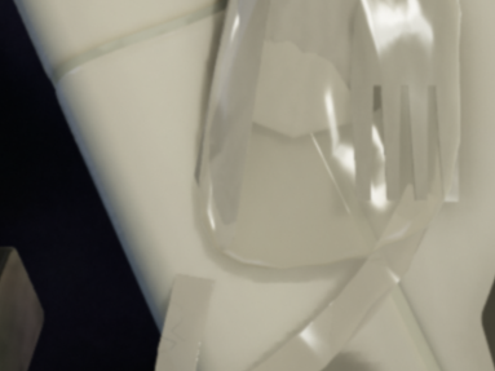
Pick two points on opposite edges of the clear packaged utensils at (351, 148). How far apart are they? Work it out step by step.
True span ≈ 5.7 cm
Opposite edges: (204, 124), (458, 166)
Apparent span = √((458 − 204)² + (166 − 124)²) = 257 px
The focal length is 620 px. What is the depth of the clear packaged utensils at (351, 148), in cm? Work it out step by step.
Depth = focal length × true span / apparent span = 620 × 5.7 / 257 = 13.8 cm
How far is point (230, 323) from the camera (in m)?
0.14
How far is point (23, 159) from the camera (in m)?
0.47
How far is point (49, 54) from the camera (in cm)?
14.9
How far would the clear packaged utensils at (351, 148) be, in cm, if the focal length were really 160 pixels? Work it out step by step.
Depth = focal length × true span / apparent span = 160 × 5.7 / 257 = 3.5 cm
